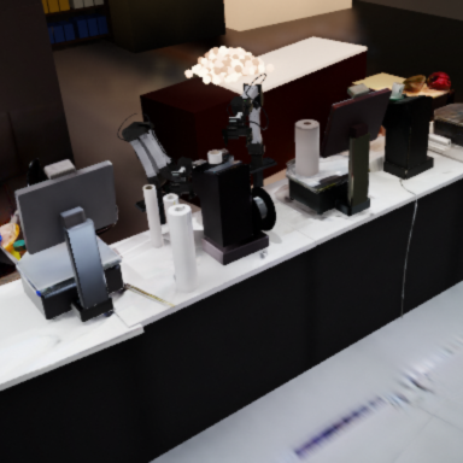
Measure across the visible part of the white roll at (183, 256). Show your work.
True size ≈ 37.0 cm
Edges: (178, 203), (187, 292)
Apparent size = √((187 - 178)² + (292 - 203)²) = 89 px
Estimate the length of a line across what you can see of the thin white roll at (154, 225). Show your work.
True size ≈ 29.8 cm
Edges: (148, 184), (158, 248)
Apparent size = √((158 - 148)² + (248 - 184)²) = 65 px
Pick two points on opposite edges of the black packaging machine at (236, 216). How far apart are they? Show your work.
True size ≈ 48.5 cm
Edges: (224, 148), (244, 256)
Apparent size = √((244 - 224)² + (256 - 148)²) = 110 px
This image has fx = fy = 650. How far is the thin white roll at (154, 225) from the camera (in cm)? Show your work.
Depth = focal length · true size / apparent size = 650 · 29.8 / 65 = 298.0 cm
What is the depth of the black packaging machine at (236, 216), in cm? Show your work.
Depth = focal length · true size / apparent size = 650 · 48.5 / 110 = 286.6 cm
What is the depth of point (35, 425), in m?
2.41
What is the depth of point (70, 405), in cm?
247.6
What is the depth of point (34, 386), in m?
2.34
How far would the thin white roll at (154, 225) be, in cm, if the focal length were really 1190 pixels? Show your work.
Depth = focal length · true size / apparent size = 1190 · 29.8 / 65 = 545.6 cm
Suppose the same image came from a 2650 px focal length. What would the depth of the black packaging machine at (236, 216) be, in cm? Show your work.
Depth = focal length · true size / apparent size = 2650 · 48.5 / 110 = 1168.4 cm
